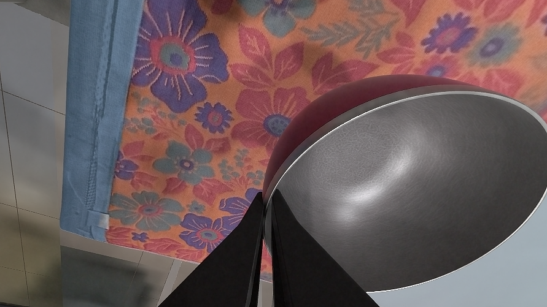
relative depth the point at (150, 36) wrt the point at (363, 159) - 7.4 centimeters
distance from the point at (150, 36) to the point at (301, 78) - 16.2 centimeters
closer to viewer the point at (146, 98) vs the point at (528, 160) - the point at (528, 160)
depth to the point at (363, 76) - 25.7 centimeters
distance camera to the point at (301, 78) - 25.4 centimeters
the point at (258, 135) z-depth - 29.2 centimeters
